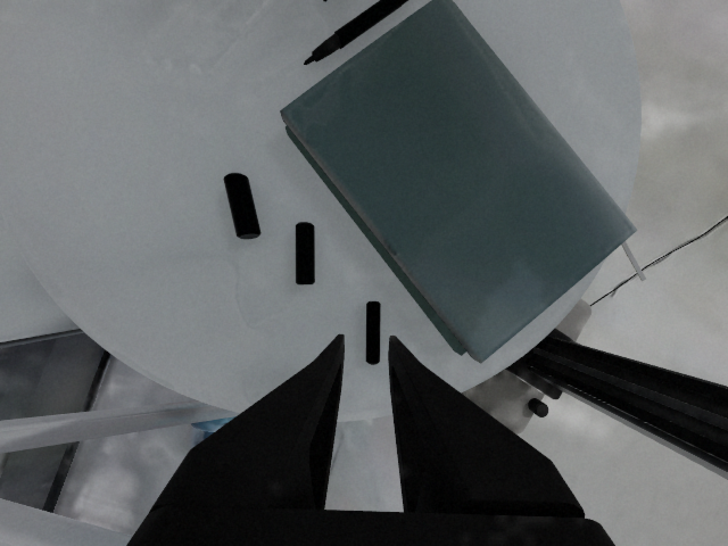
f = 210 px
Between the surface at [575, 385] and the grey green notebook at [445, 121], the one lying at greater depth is the surface at [575, 385].
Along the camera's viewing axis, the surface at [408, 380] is 0.07 meters out.
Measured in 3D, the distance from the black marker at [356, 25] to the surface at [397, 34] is 0.03 meters.
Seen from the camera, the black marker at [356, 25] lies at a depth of 0.16 meters.
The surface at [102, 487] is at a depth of 0.59 meters.
